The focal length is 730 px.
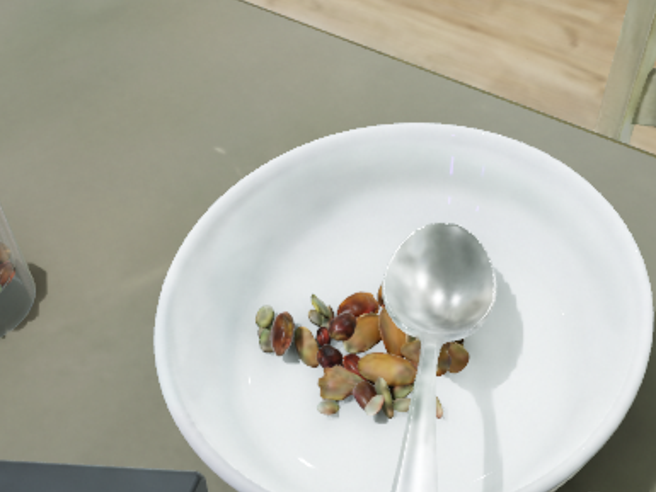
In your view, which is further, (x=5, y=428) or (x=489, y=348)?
(x=5, y=428)

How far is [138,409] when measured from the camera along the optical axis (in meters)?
0.31

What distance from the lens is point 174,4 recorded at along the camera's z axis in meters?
0.52

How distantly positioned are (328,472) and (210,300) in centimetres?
7.6

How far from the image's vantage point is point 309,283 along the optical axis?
0.30 meters

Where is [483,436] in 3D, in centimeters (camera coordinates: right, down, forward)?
(5.5, 6.7, 25.2)

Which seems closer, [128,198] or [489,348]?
[489,348]

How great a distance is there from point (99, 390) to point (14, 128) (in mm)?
202

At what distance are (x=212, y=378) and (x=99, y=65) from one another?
11.38 inches

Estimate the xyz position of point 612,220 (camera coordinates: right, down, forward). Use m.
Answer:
(0.099, -0.009, 0.246)

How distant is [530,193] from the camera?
28.0 cm

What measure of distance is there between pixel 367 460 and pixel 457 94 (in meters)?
0.23

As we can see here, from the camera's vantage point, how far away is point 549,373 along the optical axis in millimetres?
260

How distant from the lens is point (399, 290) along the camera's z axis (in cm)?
25.7

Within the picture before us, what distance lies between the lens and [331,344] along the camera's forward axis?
0.29 meters

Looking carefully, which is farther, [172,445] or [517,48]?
[517,48]

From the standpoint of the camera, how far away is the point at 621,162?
361 millimetres
